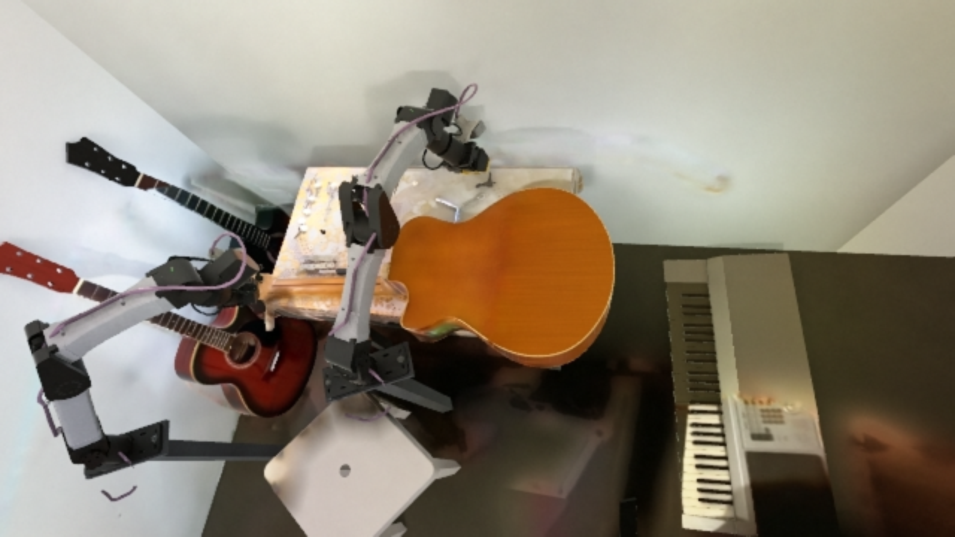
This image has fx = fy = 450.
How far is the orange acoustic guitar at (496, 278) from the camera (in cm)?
97.6
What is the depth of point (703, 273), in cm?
157.6
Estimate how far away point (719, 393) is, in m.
1.432
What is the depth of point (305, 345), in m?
1.743
